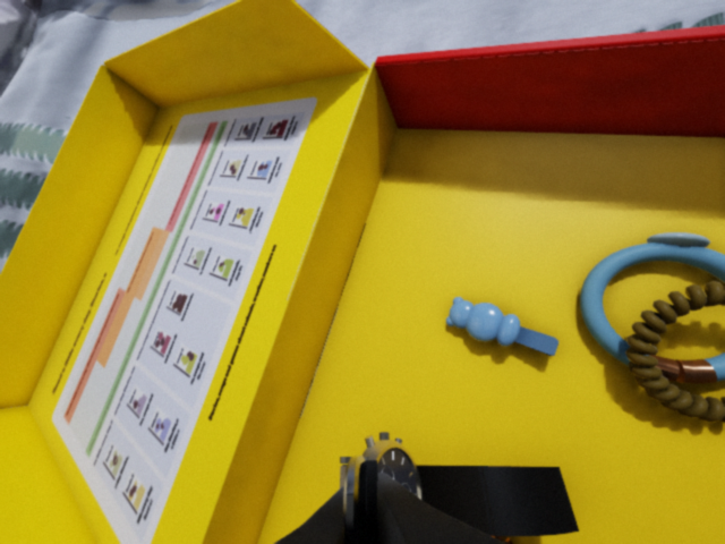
Depth comparison between the light blue bangle at (593, 294) and the brown coil hair tie at (651, 384): which is farther?
A) the brown coil hair tie
B) the light blue bangle
B
What depth does the camera see the point at (34, 466) at?
A) 44cm
B) 22cm
B
Estimate how far from the lens the blue hair clip at (465, 312) is.
A) 32cm
B) 17cm
B
Camera-to-point at (283, 309) range?
A) 23cm
B) 16cm
B
Estimate how far the blue hair clip at (465, 312) lies from the brown coil hair tie at (651, 384) in the physical scene.
A) 6cm
B) 4cm
C) 8cm
C
Estimate how far from the lens the point at (401, 206) is.
A) 21cm
B) 12cm
A
Which object lies further away from the lens, the point at (642, 275) or the point at (231, 221)?
A) the point at (642, 275)
B) the point at (231, 221)
B
